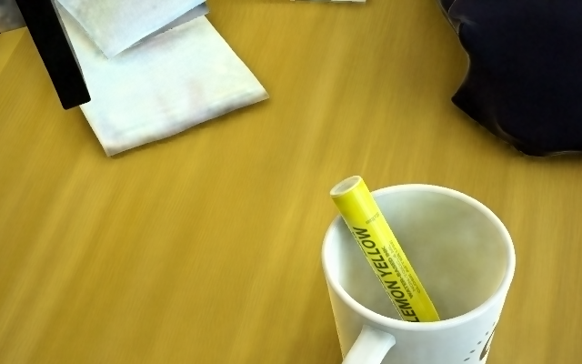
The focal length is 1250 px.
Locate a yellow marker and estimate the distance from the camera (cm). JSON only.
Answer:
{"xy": [357, 208], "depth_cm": 62.4}

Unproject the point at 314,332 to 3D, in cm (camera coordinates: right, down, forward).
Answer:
(1.3, 8.5, 70.1)

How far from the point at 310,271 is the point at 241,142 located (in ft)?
0.395

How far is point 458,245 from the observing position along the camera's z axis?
2.172ft

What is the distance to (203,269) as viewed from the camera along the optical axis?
0.737 metres

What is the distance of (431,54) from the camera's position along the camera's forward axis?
86.6 cm

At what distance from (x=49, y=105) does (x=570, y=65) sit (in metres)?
0.346

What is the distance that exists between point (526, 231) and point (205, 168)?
0.675ft

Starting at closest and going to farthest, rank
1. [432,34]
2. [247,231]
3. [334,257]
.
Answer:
[334,257], [247,231], [432,34]

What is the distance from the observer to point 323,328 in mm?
703

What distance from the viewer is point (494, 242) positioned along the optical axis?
635 millimetres

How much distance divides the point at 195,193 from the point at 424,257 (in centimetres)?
17.1

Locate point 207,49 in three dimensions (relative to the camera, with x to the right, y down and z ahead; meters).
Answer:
(-0.058, -0.092, 0.866)

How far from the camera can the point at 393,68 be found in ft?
2.812

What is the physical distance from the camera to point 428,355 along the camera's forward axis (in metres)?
0.607

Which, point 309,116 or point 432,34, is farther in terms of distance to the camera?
point 432,34

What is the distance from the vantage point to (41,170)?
803mm
